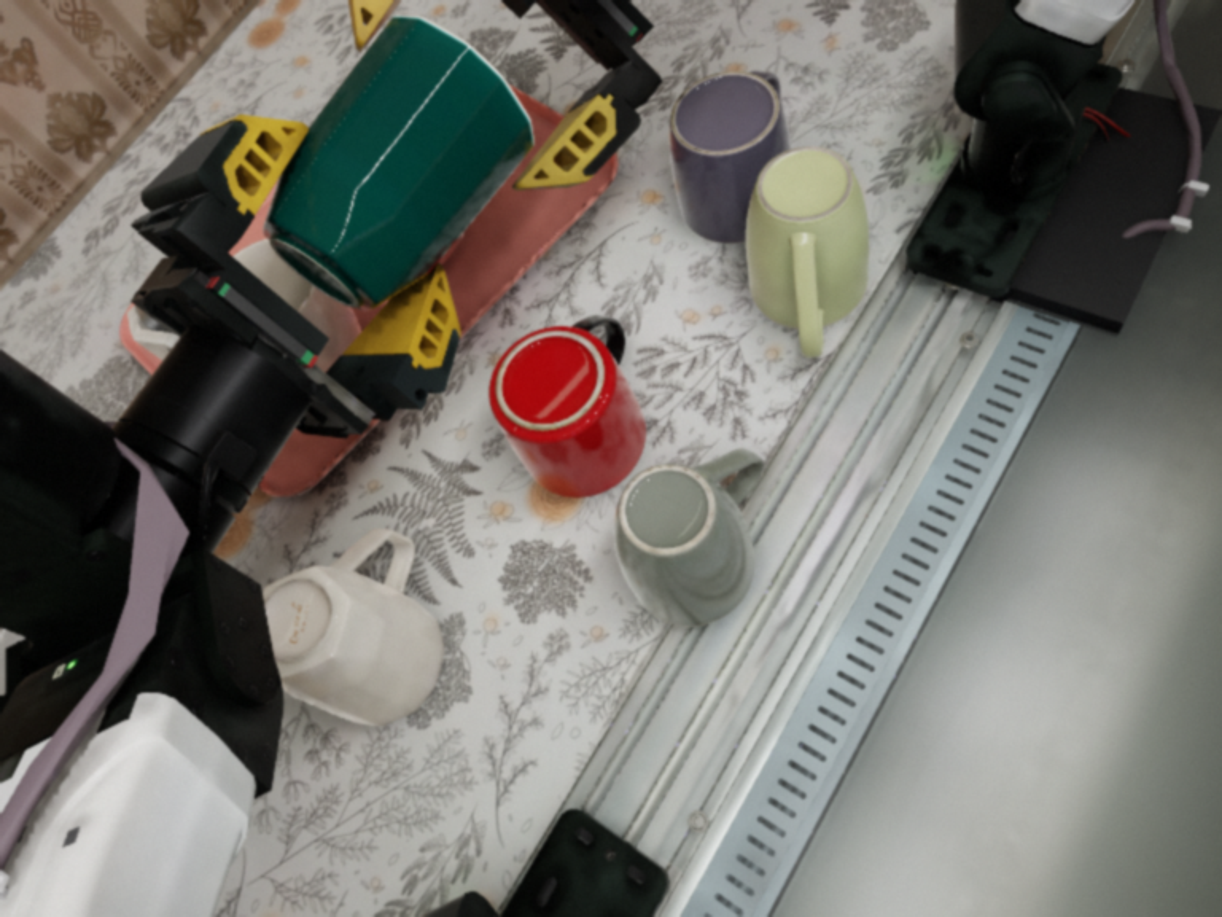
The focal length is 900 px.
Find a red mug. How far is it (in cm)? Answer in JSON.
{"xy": [591, 405], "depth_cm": 53.6}
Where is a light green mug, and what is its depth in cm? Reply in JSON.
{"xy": [829, 280], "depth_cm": 57.3}
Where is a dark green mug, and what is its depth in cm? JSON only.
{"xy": [404, 169], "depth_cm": 37.6}
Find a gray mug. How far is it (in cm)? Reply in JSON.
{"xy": [667, 524], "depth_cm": 48.1}
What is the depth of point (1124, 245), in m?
0.58
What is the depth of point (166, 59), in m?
0.90
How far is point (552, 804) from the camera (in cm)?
53.2
